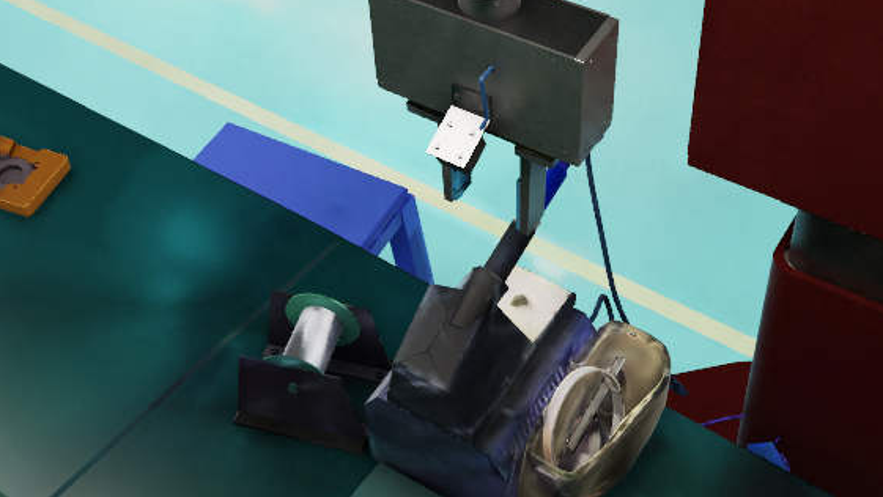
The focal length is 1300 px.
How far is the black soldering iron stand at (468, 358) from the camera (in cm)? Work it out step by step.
Real size ~ 11.2 cm
Endpoints: (433, 426), (507, 284)
Size in pixels = sqrt((507 - 433)**2 + (426 - 284)**2) = 160 px
Depth = focal length * real size / size in pixels = 1300 * 11.2 / 160 = 91.0 cm
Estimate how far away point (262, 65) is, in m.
2.488
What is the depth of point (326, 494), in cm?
99.6
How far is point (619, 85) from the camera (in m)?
2.360
